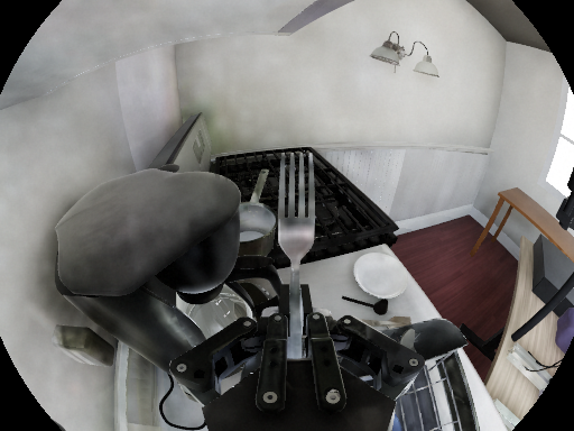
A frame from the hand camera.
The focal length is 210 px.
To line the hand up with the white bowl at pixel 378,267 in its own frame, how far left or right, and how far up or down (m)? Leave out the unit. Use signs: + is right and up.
0.226, -0.149
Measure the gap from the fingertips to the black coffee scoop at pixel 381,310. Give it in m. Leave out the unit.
0.331
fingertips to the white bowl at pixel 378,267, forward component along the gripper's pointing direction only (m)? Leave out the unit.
0.307
